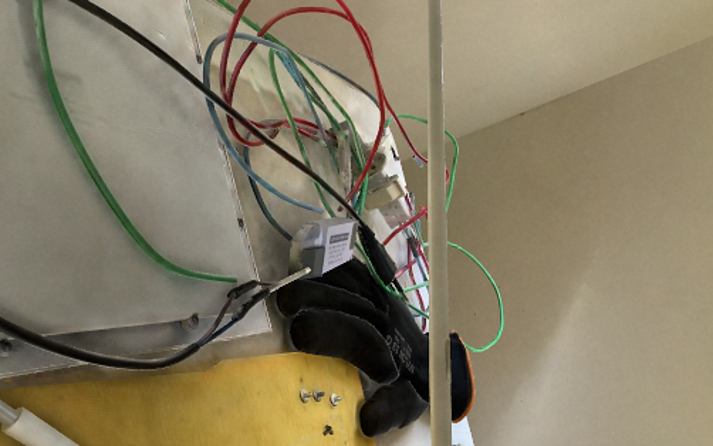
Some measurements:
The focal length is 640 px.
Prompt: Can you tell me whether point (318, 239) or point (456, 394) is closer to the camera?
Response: Point (318, 239)

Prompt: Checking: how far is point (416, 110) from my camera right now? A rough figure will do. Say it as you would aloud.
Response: One hundred five centimetres

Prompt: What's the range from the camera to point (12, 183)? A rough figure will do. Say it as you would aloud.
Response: Twenty-five centimetres

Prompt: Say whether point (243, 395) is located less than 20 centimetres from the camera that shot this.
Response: No

